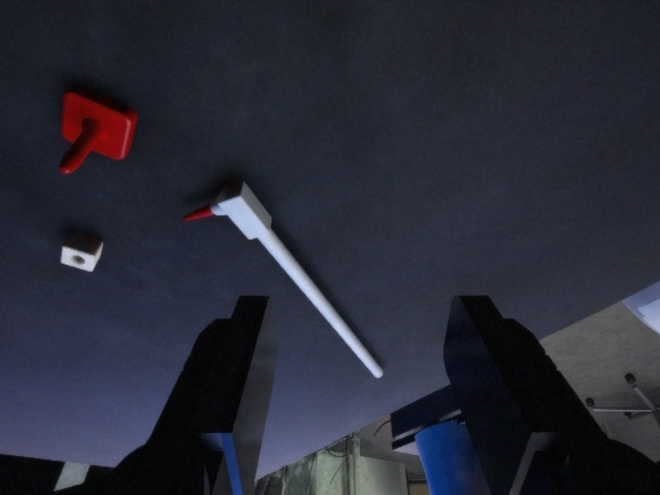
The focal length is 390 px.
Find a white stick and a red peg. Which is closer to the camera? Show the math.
White stick: pixel (238, 191), depth ≈ 18.4 cm
Red peg: pixel (84, 123), depth ≈ 15.9 cm
Depths: 15.9 < 18.4
Closer to the camera: red peg
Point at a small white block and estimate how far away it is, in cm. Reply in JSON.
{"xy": [79, 244], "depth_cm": 21.4}
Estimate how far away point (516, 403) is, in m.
0.060
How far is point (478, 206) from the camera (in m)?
0.204
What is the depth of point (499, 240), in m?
0.222
